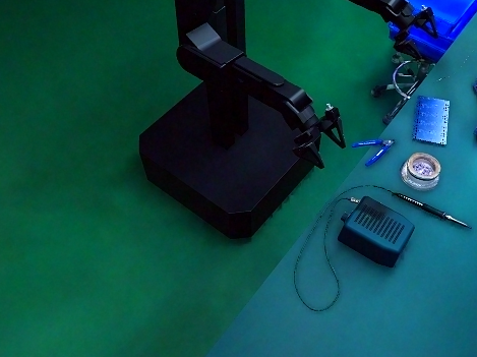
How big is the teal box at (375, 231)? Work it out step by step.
Physical size ~ 18.3 cm
Edge pixels: (343, 213), (404, 247)
Apparent size = sqrt((404 - 343)**2 + (247 - 213)**2) = 70 px
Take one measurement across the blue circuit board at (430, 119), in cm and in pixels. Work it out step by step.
Physical size ~ 10.3 cm
Edge pixels: (415, 117), (447, 122)
Apparent size = sqrt((447 - 415)**2 + (122 - 117)**2) = 32 px
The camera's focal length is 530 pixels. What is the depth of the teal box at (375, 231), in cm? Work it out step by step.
Distance from the camera = focal length * physical size / apparent size = 530 * 18.3 / 70 = 138.6 cm
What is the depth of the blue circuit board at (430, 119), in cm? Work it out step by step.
Distance from the camera = focal length * physical size / apparent size = 530 * 10.3 / 32 = 170.6 cm
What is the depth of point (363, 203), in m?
1.408
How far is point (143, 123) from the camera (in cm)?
260.3
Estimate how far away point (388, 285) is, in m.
1.372
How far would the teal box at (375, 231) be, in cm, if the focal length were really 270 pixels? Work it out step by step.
Distance from the camera = focal length * physical size / apparent size = 270 * 18.3 / 70 = 70.6 cm
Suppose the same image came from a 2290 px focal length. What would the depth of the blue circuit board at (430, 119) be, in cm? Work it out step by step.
Distance from the camera = focal length * physical size / apparent size = 2290 * 10.3 / 32 = 737.1 cm
